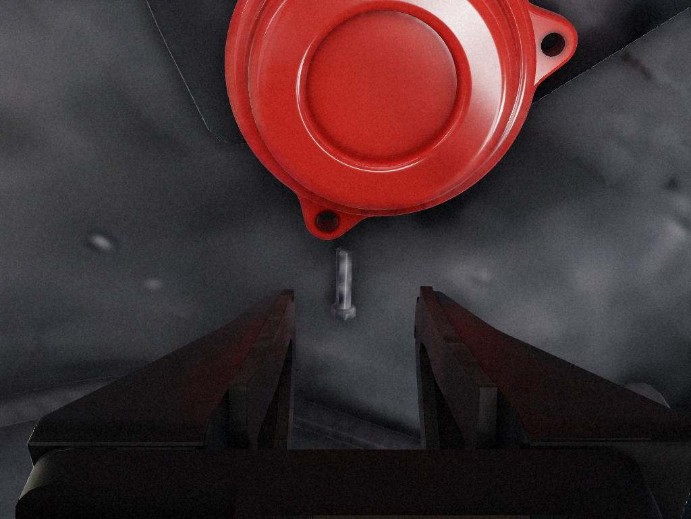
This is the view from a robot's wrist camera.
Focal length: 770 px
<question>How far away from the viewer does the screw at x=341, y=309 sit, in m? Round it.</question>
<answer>~0.19 m</answer>
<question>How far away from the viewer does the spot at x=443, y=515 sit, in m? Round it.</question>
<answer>~0.08 m</answer>
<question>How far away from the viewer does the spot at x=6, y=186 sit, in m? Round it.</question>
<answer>~0.18 m</answer>
